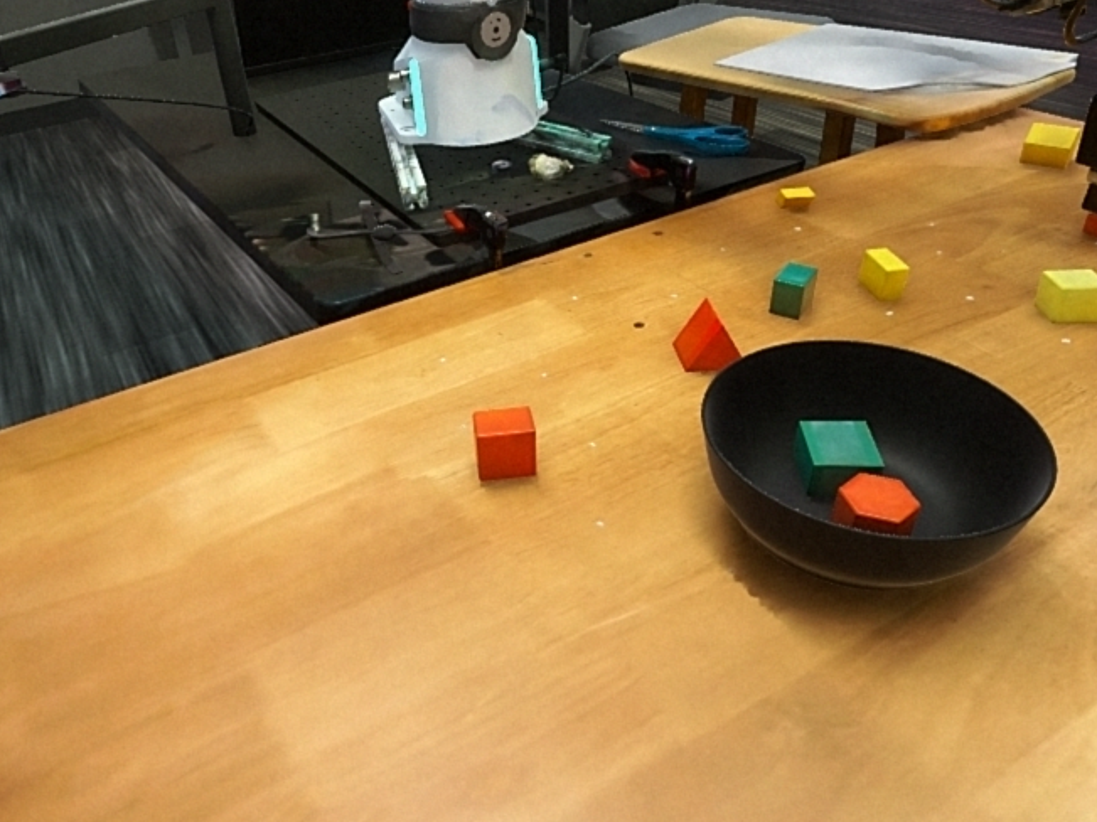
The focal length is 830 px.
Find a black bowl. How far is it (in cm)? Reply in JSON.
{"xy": [919, 415], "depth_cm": 50.2}
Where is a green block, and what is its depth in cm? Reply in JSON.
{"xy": [838, 450], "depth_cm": 48.3}
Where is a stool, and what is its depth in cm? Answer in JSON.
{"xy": [684, 61], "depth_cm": 119.3}
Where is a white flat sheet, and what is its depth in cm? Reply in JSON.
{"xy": [804, 53], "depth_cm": 116.2}
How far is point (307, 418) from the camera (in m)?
0.606
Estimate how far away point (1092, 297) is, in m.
0.610
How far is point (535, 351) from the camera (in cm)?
65.4
